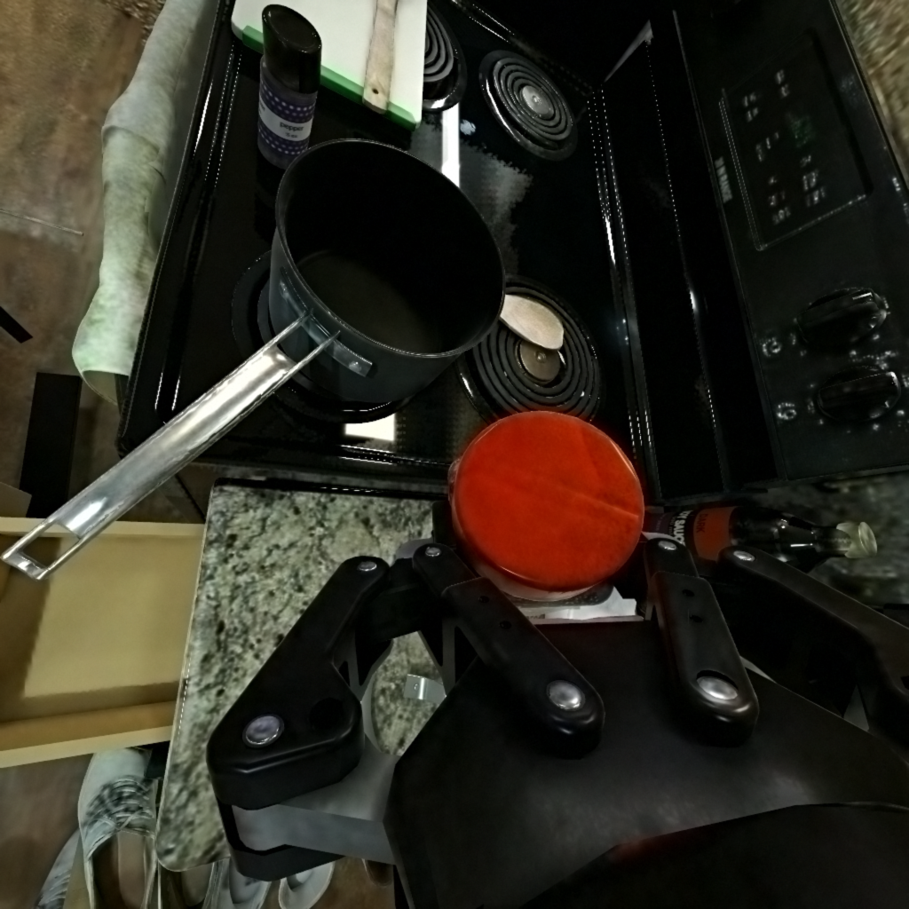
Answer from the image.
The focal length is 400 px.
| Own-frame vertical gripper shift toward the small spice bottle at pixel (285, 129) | up |
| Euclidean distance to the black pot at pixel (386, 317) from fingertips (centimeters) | 29.8 |
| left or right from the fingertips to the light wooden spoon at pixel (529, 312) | right |
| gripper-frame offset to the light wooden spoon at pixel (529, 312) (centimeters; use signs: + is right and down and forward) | [8.4, -9.5, 36.5] |
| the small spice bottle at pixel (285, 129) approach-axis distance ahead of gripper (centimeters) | 29.0 |
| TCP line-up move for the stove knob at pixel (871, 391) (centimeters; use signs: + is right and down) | [33.4, -2.5] |
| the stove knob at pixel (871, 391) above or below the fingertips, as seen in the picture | above |
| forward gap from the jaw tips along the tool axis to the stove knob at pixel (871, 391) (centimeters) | 17.1 |
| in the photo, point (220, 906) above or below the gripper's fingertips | below |
